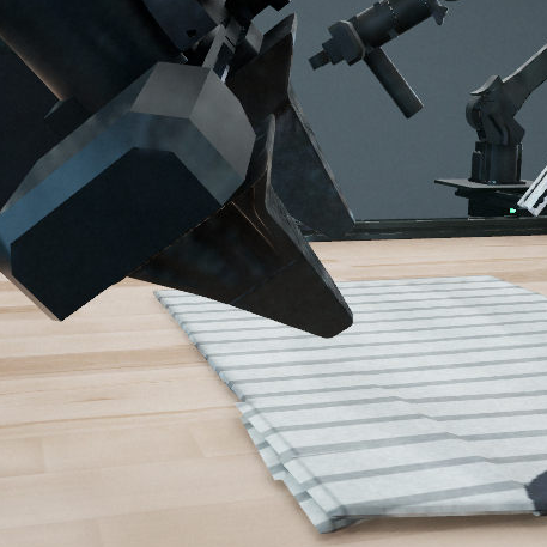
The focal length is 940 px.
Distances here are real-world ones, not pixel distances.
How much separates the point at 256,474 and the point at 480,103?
1.058 m

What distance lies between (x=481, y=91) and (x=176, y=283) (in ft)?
3.798

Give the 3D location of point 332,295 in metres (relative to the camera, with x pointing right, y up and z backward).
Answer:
(0.017, -0.006, -0.277)

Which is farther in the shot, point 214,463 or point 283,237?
point 214,463

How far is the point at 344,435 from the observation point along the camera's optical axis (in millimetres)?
406

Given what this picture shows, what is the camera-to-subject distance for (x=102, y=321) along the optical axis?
0.632 metres

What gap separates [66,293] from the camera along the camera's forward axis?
0.713 ft

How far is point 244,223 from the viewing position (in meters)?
0.260

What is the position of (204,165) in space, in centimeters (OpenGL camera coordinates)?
(-1.5, 2.3, -20.0)

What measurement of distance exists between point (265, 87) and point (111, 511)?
0.165 m

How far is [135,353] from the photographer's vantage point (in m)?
0.557

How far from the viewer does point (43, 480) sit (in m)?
0.377

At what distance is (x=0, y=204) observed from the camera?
1892 mm

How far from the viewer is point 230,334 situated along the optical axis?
0.584 metres

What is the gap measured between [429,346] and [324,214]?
9.75 inches

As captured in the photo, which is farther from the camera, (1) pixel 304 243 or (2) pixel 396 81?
(2) pixel 396 81

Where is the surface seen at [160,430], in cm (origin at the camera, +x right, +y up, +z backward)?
(-5.2, -7.2, -43.4)

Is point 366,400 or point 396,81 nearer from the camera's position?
point 366,400

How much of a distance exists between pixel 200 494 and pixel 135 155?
0.202 m

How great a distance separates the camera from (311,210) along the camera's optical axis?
1.111 ft

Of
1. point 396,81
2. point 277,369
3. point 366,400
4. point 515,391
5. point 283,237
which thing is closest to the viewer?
point 283,237

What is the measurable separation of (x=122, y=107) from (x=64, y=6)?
5.6 cm

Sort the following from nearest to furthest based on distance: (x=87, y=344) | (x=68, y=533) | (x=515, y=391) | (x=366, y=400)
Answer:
(x=68, y=533) < (x=366, y=400) < (x=515, y=391) < (x=87, y=344)
